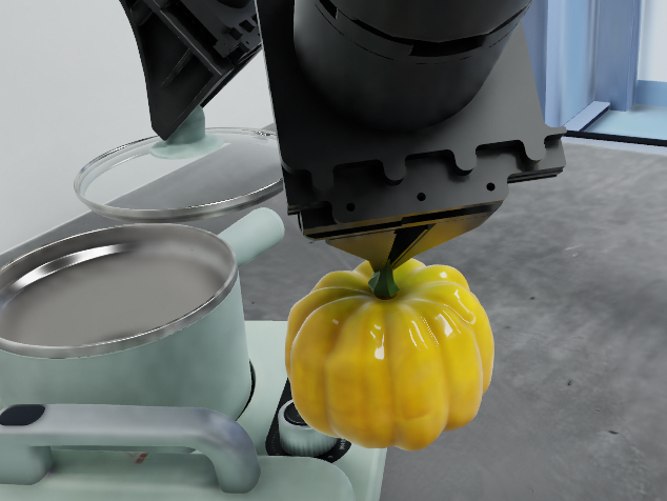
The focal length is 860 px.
Q: Work out how far point (458, 425) is from the camera's viewpoint. In centimeters, please. Tell me briefly.
A: Close to 32.4 cm.
Q: Depth to the lid at (191, 173), please. In centimeters, please. Tell me briefly.
A: It's about 55.4 cm away.
Q: between point (640, 258) and the yellow pumpkin at (398, 332) which is further from camera
Tell me briefly.
A: Farther: point (640, 258)
Q: i need the depth for point (73, 393)
In centimeters, please. Tell me briefly.
A: Roughly 47.4 cm from the viewpoint.
